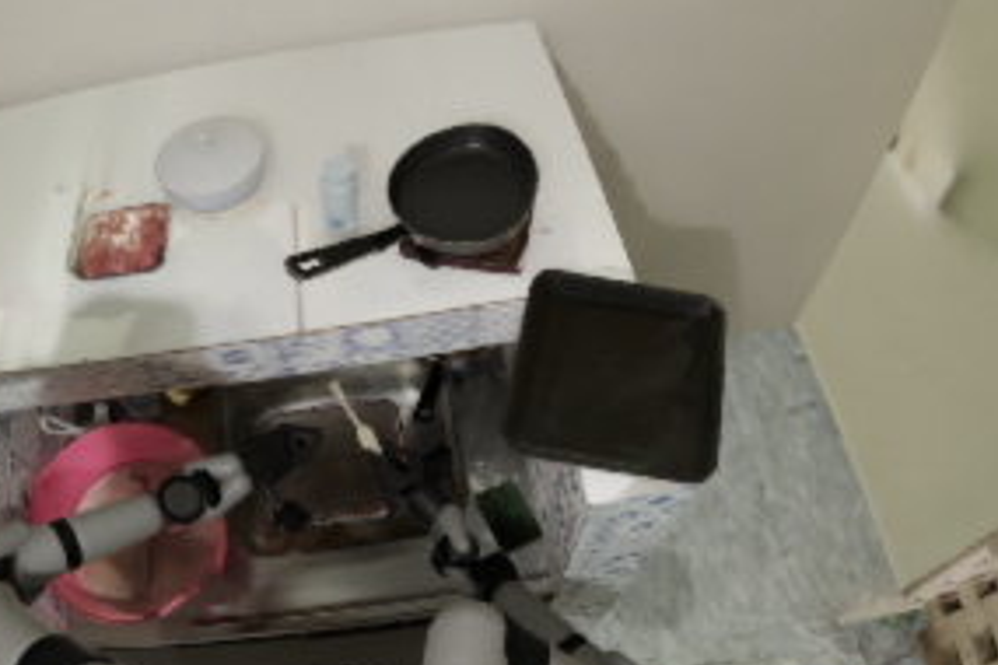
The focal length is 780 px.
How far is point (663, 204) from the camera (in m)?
1.772
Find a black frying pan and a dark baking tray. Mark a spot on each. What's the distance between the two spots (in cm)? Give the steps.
Black frying pan: at (449, 176), depth ≈ 103.4 cm
Dark baking tray: at (649, 400), depth ≈ 86.5 cm
Offset across the image ≈ 36.1 cm
Depth offset = 103.4 - 86.5 = 16.9 cm
Distance = √(offset across the image² + depth offset²) = √(36.1² + 16.9²) = 39.9 cm
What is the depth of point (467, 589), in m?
0.992
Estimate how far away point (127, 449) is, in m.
1.175
